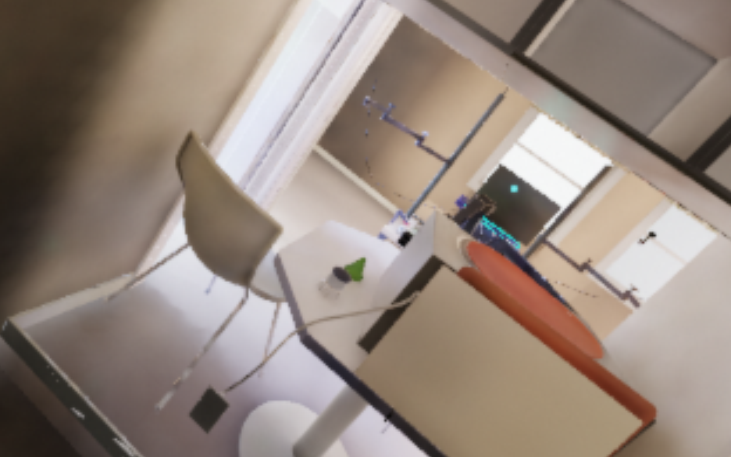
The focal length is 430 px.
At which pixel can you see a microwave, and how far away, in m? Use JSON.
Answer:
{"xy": [397, 296], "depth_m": 0.947}

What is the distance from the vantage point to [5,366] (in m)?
1.18

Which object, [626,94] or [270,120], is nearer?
[626,94]

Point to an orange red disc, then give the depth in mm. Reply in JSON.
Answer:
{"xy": [516, 310], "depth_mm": 884}

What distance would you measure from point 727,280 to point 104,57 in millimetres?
1525

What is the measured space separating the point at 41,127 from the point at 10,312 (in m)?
0.67

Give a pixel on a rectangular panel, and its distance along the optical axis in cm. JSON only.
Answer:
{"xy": [486, 362], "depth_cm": 89.1}

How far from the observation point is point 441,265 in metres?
0.91

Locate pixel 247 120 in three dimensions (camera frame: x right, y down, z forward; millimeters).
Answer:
(-671, -605, 2295)

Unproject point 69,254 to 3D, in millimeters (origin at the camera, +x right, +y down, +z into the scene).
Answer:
(-909, 73, 1248)

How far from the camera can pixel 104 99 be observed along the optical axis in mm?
955

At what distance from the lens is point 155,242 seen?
161.3 cm

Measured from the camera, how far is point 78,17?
767mm

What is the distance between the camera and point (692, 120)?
0.83 m

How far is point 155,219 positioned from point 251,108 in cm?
97.8

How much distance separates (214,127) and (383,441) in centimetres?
150.9

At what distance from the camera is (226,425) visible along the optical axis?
4.956 ft

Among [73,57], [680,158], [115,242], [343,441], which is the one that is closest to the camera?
[680,158]

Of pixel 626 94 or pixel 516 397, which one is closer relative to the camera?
pixel 516 397

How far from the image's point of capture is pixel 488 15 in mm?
1021
